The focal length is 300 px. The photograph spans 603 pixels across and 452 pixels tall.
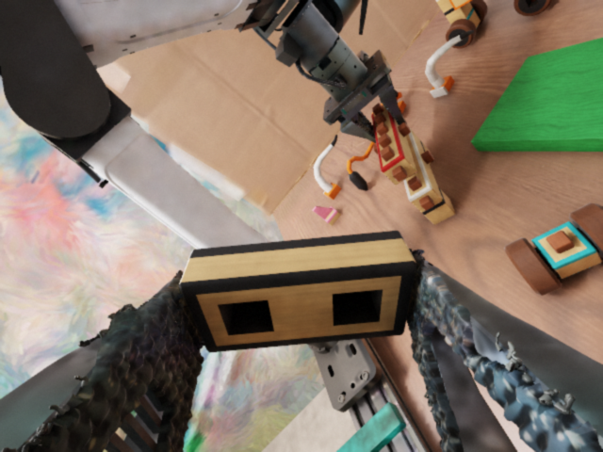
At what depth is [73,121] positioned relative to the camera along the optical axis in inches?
9.16

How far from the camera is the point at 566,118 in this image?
1.110 feet

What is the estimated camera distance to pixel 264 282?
0.264ft

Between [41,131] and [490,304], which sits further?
[41,131]

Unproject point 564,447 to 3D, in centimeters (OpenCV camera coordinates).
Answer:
(3.3, 2.8, 3.8)

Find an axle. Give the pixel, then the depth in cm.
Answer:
[568, 247], 24.9 cm

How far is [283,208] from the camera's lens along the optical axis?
88.3 centimetres

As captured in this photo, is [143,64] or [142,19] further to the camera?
[143,64]

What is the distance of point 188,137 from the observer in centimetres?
78.5

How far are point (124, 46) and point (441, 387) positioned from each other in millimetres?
348

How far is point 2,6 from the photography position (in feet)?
0.690

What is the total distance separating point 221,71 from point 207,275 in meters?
0.787

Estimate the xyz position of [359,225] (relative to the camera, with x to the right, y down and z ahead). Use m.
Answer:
(0.106, -0.001, 0.560)

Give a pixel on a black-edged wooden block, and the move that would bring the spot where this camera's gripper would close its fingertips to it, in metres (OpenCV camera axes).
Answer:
(301, 277), offset (0.000, -0.005, -0.019)

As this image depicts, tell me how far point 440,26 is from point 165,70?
2.211 feet

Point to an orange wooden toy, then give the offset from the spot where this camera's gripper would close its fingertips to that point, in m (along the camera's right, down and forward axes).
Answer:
[358,178], offset (0.108, -0.109, 0.479)

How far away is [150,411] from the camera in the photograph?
2.76 inches

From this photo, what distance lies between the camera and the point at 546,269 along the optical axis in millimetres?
255

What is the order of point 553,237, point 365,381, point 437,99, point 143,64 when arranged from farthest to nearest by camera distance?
1. point 143,64
2. point 437,99
3. point 365,381
4. point 553,237

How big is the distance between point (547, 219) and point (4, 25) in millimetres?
493
